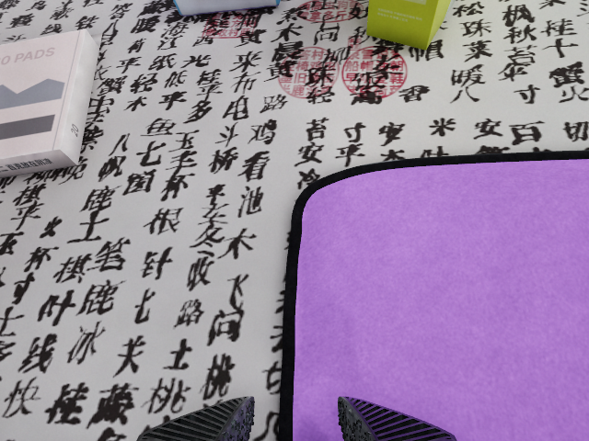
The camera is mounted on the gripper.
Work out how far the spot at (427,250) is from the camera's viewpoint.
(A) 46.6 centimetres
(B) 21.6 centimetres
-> B
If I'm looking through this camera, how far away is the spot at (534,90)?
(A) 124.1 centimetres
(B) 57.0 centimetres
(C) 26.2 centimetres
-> C
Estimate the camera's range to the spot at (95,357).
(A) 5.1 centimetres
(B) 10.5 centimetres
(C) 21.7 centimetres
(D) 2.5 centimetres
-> C
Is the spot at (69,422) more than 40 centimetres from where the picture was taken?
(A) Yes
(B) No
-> B
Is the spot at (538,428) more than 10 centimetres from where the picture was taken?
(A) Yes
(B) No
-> A
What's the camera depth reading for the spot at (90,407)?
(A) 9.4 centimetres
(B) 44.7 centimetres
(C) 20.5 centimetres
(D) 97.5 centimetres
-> C
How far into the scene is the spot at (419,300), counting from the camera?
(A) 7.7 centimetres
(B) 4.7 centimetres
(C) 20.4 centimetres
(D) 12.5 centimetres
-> C
